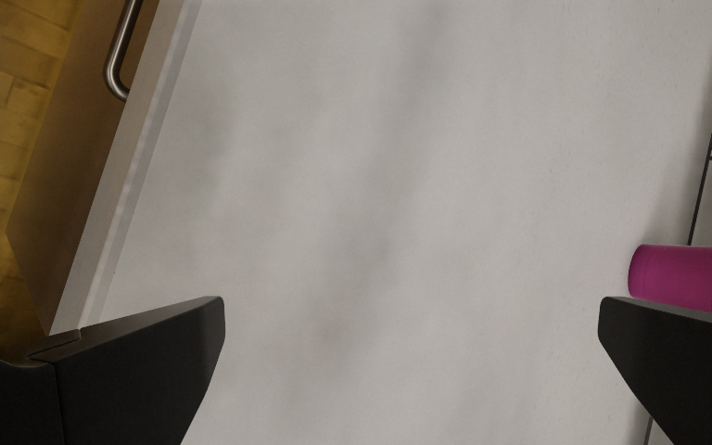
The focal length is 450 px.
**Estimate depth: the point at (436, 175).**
About 23.7 centimeters.

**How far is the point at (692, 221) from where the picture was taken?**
About 56.1 centimeters.

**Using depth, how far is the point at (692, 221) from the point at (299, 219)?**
About 58.0 centimeters.

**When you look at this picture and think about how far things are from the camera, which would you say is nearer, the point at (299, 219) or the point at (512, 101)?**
The point at (299, 219).

